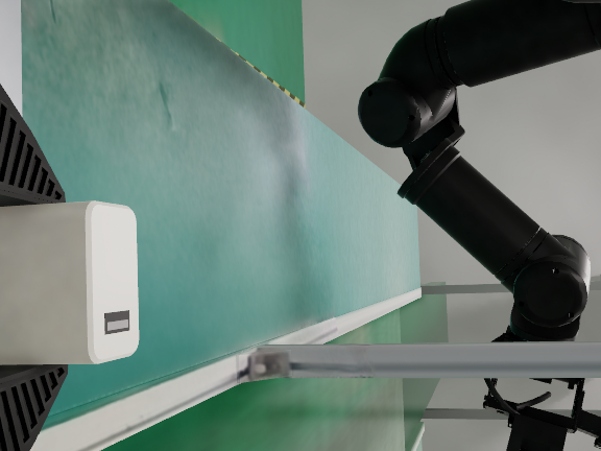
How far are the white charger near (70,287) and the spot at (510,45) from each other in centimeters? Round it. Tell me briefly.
Approximately 63cm.
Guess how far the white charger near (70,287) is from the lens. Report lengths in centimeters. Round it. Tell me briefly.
Close to 18cm.
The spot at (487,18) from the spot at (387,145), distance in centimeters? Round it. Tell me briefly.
~17cm
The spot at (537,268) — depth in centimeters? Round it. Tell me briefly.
The depth is 79cm.
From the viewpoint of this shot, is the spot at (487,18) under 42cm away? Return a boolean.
False
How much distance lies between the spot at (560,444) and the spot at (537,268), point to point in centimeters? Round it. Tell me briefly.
Around 18cm, point to point.
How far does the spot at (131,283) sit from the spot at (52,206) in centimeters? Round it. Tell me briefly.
Around 3cm.
